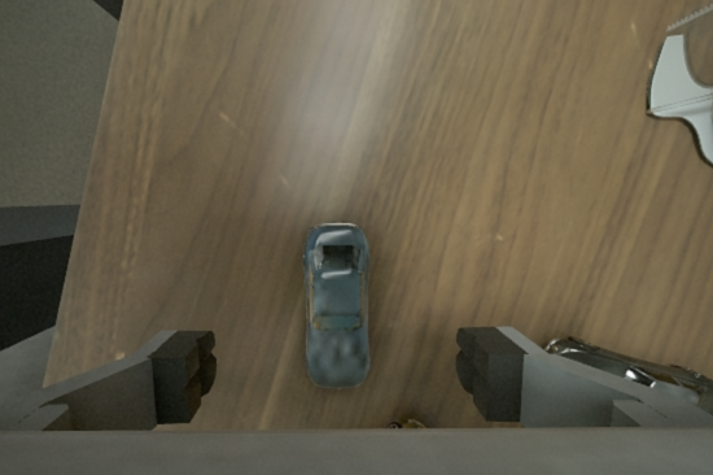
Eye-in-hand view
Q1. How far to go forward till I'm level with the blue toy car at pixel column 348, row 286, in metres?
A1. 0.023 m

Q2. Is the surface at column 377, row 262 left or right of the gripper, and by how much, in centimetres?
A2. 2.0 cm right

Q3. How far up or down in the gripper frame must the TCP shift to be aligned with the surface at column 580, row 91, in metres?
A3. 0.092 m up

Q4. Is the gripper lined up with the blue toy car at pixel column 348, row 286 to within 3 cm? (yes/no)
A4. yes

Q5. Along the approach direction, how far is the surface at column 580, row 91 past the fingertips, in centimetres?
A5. 4.3 cm

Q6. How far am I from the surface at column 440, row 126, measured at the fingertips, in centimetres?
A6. 10.0 cm

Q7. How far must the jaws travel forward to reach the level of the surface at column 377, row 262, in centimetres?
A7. 4.3 cm

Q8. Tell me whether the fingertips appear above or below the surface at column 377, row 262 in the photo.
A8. below

